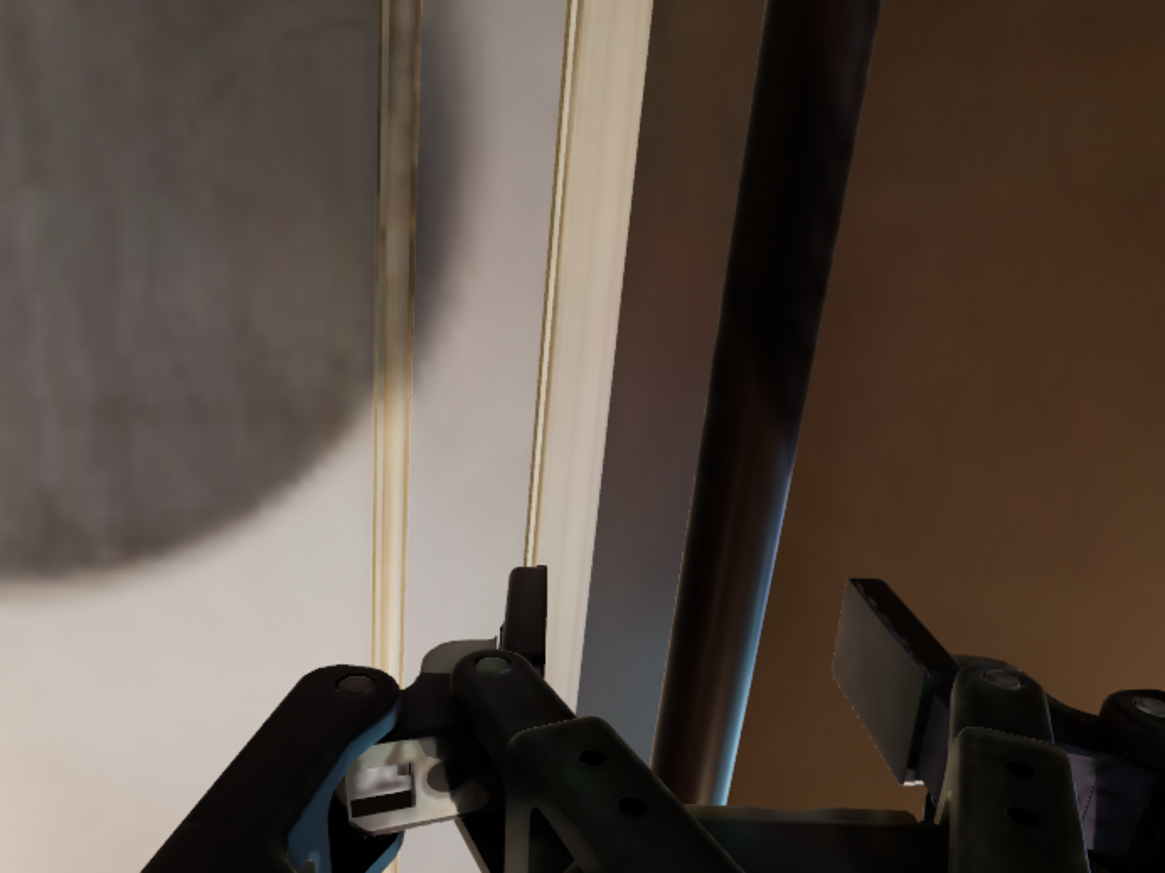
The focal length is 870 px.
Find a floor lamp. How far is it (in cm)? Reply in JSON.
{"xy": [820, 74], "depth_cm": 12.1}
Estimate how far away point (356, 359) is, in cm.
46.3
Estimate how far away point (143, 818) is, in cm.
45.2
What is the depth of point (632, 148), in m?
0.54
